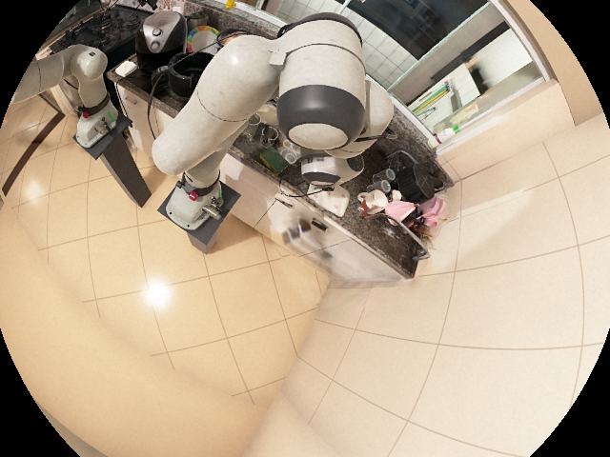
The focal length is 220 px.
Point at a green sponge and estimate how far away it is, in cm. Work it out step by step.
Position in the image: (273, 162)
Opposite edges: (264, 151), (283, 169)
Size in pixels = sqrt((283 - 264)^2 + (169 - 151)^2) = 26 px
True size ≈ 10.9 cm
Distance from the camera = focal length * true size / size in pixels = 220 * 10.9 / 26 = 92.2 cm
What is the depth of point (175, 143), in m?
0.35
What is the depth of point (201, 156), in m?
0.40
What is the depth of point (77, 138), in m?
0.52
